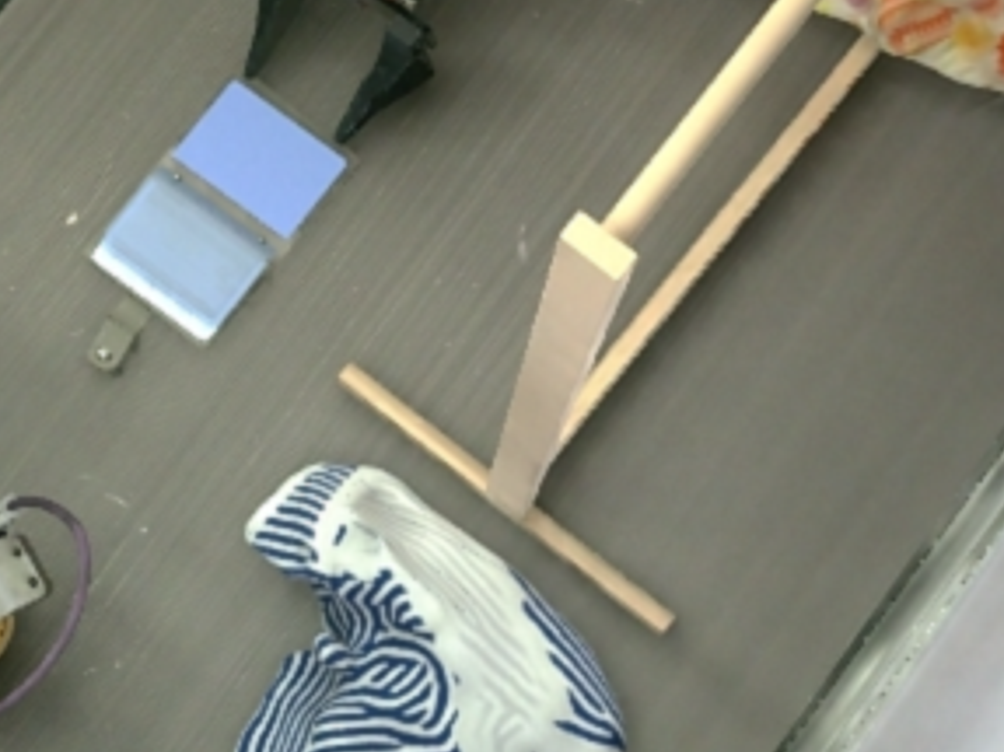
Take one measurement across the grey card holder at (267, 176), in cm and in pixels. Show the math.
Actual size: about 21.9 cm
Opposite edges: (91, 362), (303, 112)
Size in the image = sqrt((303 - 91)^2 + (362 - 112)^2) = 328 px
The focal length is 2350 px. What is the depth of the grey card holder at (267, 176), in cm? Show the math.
Depth = focal length * actual size / size in the image = 2350 * 21.9 / 328 = 156.9 cm
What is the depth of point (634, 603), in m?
1.489
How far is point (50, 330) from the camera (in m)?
1.527
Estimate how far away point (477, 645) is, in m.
1.430
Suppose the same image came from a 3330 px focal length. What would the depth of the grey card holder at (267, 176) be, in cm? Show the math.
Depth = focal length * actual size / size in the image = 3330 * 21.9 / 328 = 222.3 cm
